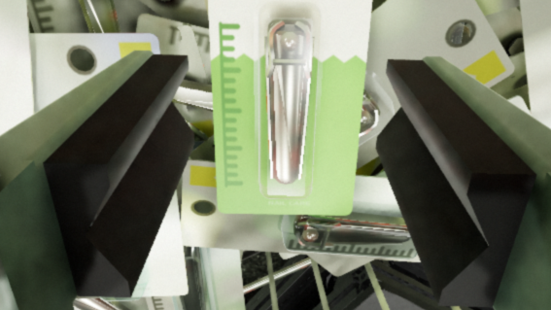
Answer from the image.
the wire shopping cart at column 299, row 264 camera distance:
0.273m
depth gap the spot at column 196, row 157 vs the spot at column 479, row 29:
0.035m
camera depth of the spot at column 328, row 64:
0.151m
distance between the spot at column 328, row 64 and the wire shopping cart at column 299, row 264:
0.157m
